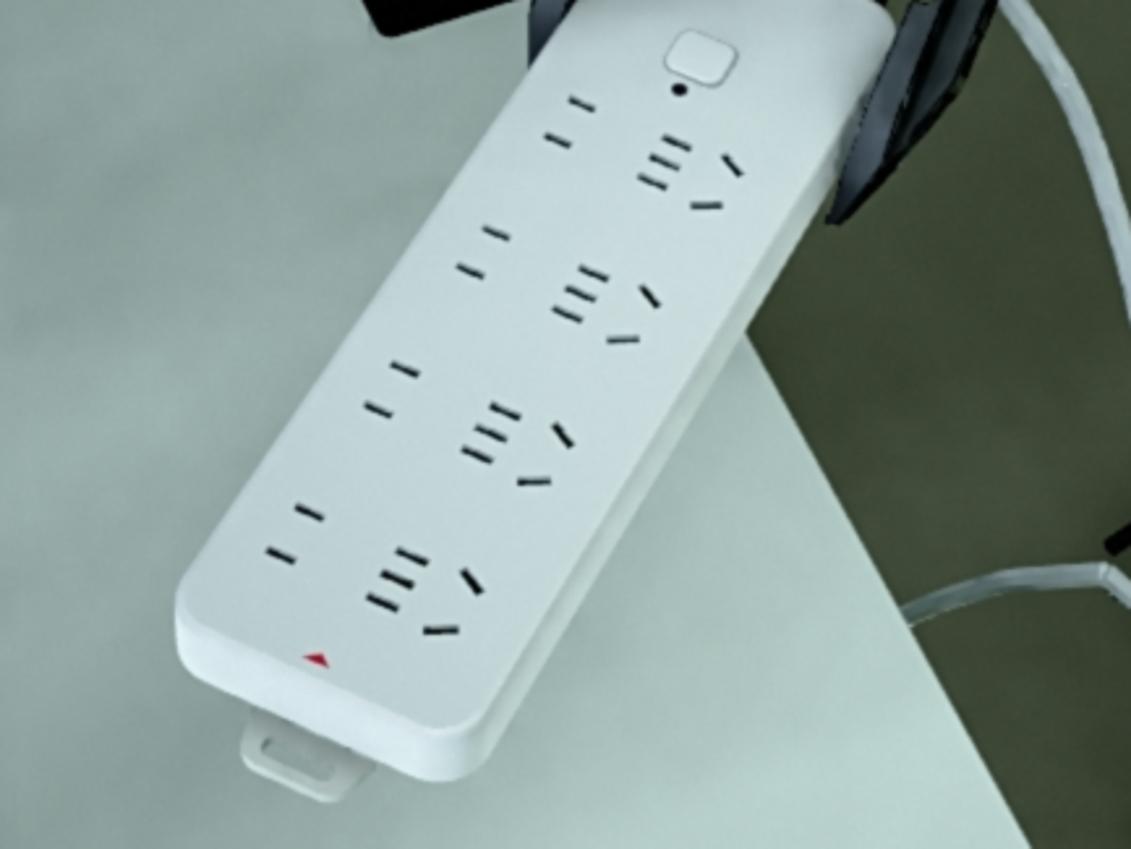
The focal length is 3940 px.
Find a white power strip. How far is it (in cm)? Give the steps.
Pixel: (549, 364)
Edges: (397, 262), (673, 446)
Span in pixels = sqrt((673 - 397)**2 + (446 - 262)**2) = 332 px
Actual span ~ 7.1 cm
Depth = focal length * actual span / span in pixels = 3940 * 7.1 / 332 = 84.3 cm
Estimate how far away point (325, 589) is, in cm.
78.3
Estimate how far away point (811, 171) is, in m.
0.862
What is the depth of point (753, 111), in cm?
87.0
